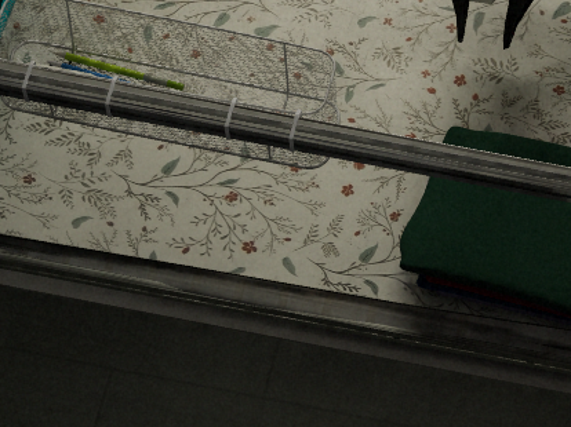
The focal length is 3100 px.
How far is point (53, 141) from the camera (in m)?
3.982
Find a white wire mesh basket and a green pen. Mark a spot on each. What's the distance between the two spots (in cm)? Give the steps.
White wire mesh basket: pixel (276, 161), depth ≈ 356.2 cm
Green pen: pixel (76, 57), depth ≈ 362.8 cm
Offset across the image ≈ 26.7 cm
Depth offset = 362.8 - 356.2 = 6.6 cm
Distance = √(offset across the image² + depth offset²) = √(26.7² + 6.6²) = 27.5 cm
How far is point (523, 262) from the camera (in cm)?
381.4
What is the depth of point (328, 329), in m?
3.934
